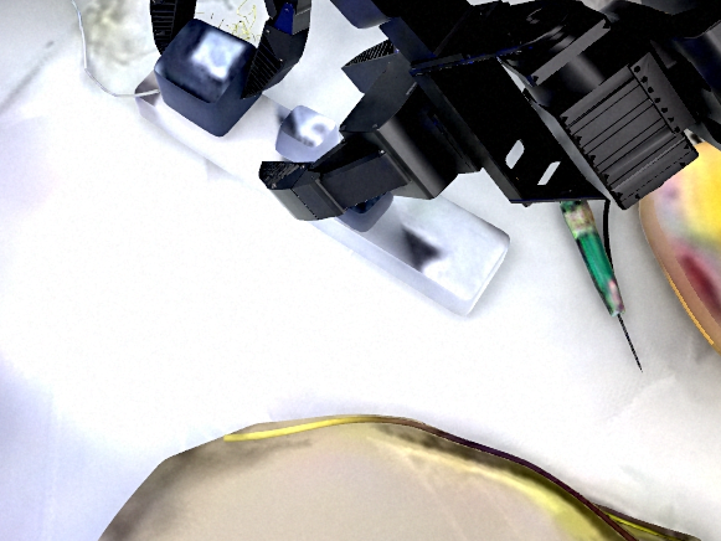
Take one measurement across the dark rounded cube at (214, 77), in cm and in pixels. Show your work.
Actual span ≈ 7.7 cm
Endpoints: (167, 46), (253, 104)
Apparent span = sqrt((253 - 167)^2 + (104 - 46)^2) = 104 px
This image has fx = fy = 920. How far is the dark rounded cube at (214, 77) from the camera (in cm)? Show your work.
Depth = focal length * actual span / apparent span = 920 * 7.7 / 104 = 68.1 cm
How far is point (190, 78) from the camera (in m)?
0.65
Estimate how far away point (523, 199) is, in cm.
48.2
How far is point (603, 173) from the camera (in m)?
0.41
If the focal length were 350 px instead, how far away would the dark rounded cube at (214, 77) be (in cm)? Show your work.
Depth = focal length * actual span / apparent span = 350 * 7.7 / 104 = 25.9 cm
